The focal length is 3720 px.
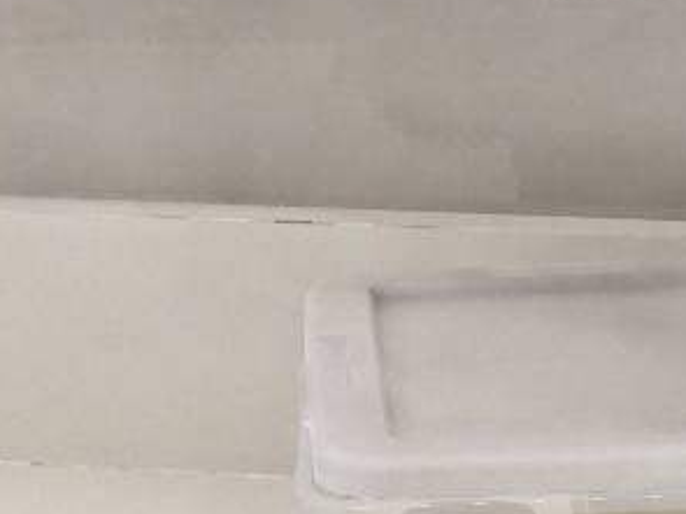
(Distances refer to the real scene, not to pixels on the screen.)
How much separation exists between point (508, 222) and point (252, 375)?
124 millimetres

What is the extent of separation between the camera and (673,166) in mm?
1429

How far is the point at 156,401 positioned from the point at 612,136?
0.218 metres

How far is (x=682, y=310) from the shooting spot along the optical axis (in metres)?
1.305

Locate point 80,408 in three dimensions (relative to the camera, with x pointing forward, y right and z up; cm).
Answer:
(151.1, -10.6, -6.1)

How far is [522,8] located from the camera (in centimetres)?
142.5

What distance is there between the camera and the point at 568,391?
122.5cm

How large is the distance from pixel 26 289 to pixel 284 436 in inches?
4.70

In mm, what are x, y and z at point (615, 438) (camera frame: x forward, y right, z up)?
(1164, 85, -57)

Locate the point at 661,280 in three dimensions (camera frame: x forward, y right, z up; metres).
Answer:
(1.334, 0.114, -0.008)

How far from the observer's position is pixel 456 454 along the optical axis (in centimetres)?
115.6

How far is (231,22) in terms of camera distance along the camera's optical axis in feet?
4.785

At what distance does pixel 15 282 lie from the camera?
1.501 m

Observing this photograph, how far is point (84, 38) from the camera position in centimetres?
147.7

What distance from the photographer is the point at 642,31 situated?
1415mm
